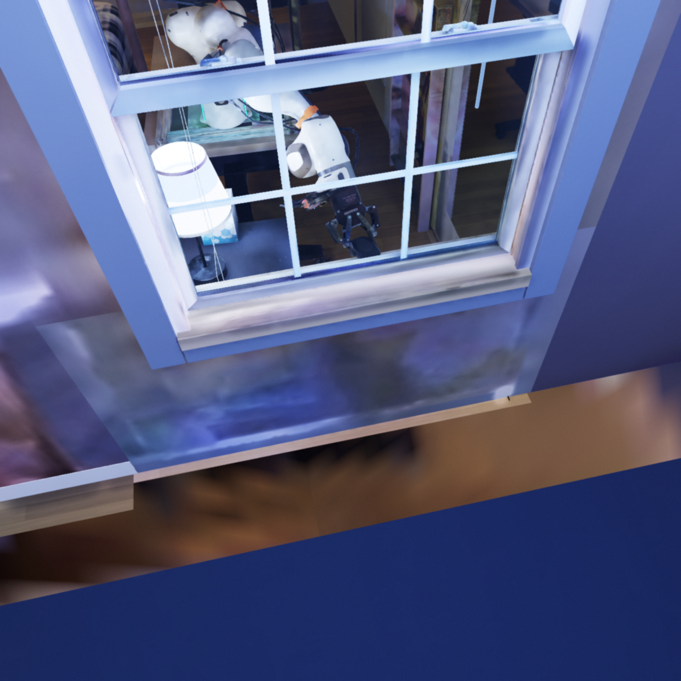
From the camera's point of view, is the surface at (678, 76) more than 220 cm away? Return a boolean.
False
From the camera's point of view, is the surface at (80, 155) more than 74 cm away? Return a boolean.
True
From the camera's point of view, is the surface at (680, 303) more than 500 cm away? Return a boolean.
False
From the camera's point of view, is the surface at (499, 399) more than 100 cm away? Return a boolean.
True
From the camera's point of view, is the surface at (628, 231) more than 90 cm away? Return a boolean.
True
